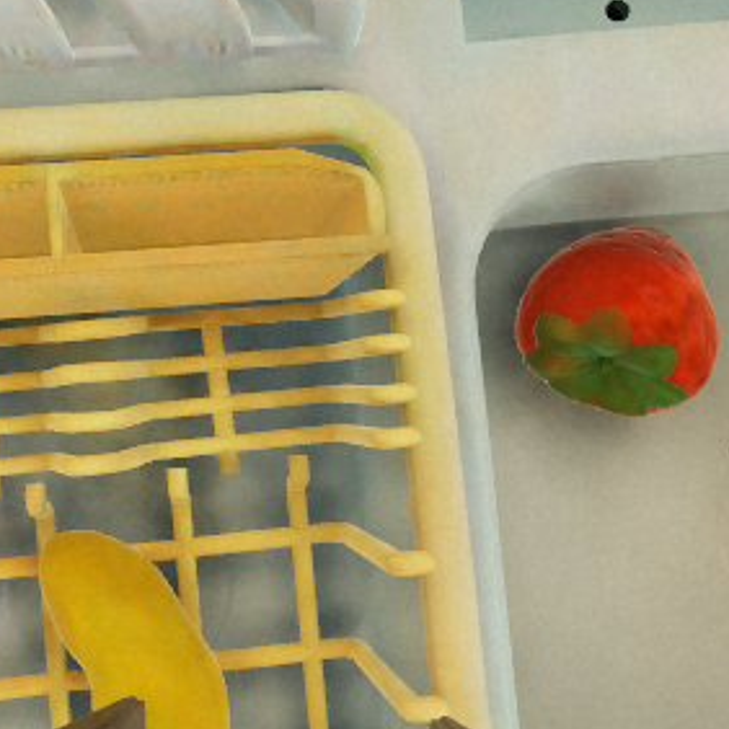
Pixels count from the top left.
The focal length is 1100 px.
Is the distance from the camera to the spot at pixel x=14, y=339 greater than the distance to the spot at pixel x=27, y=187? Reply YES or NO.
YES.
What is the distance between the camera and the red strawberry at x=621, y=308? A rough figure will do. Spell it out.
Twenty-two centimetres.
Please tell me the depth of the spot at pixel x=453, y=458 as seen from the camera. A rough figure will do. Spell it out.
Nineteen centimetres.
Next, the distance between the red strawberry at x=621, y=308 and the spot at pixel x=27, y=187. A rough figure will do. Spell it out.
Twelve centimetres.
